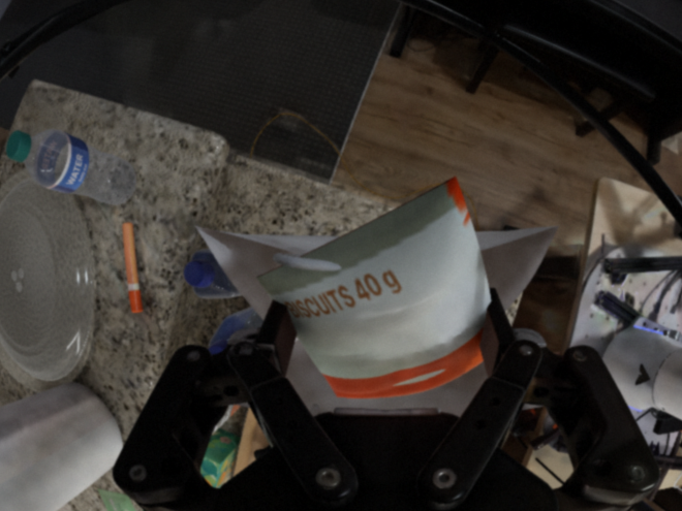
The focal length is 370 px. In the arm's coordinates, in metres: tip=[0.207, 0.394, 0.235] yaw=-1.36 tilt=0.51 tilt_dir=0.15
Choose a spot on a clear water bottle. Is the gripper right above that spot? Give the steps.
Clear water bottle: pixel (59, 172)
Where the gripper would land: (378, 271)
Offset right in the picture: about -0.334 m
Offset up in the picture: about 0.088 m
Picture right, in the arm's axes = (cos(yaw), sin(yaw)) = (cos(-1.36), sin(-1.36)) = (0.209, -0.978)
Picture up, in the arm's axes = (-sin(yaw), cos(yaw)) = (0.978, 0.209)
Move = offset right * picture right + offset up * picture up = -0.334 * (0.209, -0.978) + 0.088 * (0.978, 0.209) = (0.016, 0.345) m
Target = tip + move = (0.207, 0.394) + (0.016, 0.345) = (0.223, 0.739) m
Distance to move = sqrt(0.016^2 + 0.345^2) = 0.345 m
Lined up (within 0.02 m)? 0.345 >= 0.02, so no
